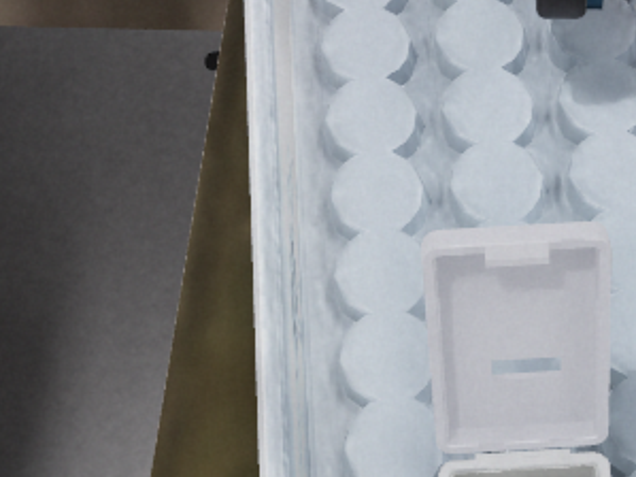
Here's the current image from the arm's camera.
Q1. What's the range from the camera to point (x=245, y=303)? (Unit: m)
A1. That's 0.182 meters.

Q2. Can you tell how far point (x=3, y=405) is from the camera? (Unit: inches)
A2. Roughly 25.6 inches.

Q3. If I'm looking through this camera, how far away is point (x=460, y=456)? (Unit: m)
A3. Close to 0.157 meters.

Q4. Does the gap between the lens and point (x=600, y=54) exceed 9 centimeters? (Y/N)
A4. Y

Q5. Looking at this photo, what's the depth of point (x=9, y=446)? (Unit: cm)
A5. Its depth is about 64.1 centimeters.

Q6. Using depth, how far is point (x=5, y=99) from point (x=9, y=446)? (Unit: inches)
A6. 7.7 inches or so.

